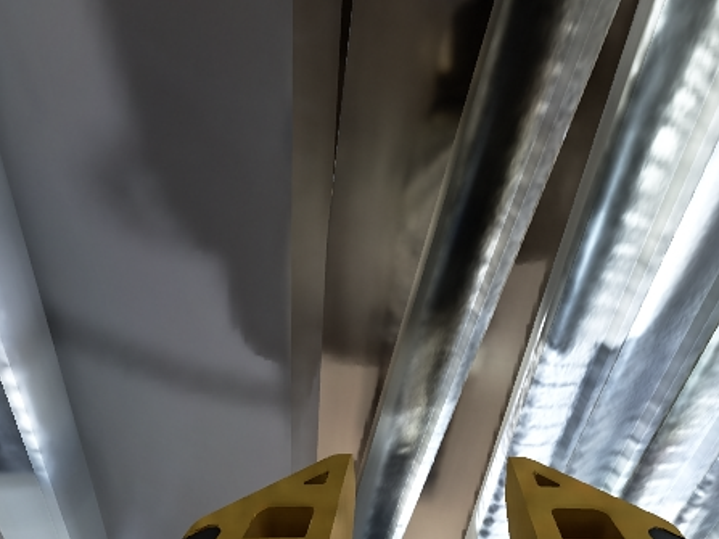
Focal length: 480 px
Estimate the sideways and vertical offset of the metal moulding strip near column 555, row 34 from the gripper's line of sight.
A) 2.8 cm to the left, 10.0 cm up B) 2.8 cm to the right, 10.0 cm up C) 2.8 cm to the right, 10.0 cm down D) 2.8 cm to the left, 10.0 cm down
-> B
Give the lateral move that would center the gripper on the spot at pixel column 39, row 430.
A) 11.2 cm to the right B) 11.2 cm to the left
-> B
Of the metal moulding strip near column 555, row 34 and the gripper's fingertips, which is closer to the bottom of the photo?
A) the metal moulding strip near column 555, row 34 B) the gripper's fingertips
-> B
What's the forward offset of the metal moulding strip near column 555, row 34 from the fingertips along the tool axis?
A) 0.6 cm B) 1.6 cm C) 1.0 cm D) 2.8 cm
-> D
